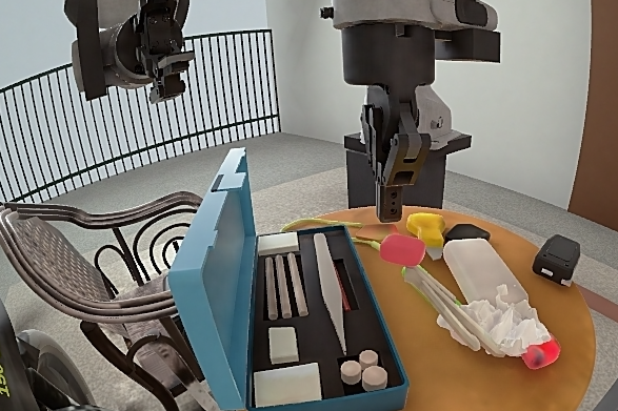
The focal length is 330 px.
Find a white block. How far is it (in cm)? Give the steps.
Location: (268, 243)
Opposite edges: (258, 246), (297, 241)
Apparent span = sqrt((297 - 258)^2 + (246 - 241)^2) = 39 px
True span: about 3.4 cm
Depth = focal length * true span / apparent span = 330 * 3.4 / 39 = 28.8 cm
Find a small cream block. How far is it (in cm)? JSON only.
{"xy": [285, 353], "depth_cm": 17.6}
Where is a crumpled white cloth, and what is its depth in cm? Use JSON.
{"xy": [493, 310], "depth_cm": 19.7}
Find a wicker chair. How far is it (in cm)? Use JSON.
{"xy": [159, 360], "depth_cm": 72.3}
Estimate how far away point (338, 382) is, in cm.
16.3
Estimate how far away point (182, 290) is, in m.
0.10
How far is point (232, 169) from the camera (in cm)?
19.9
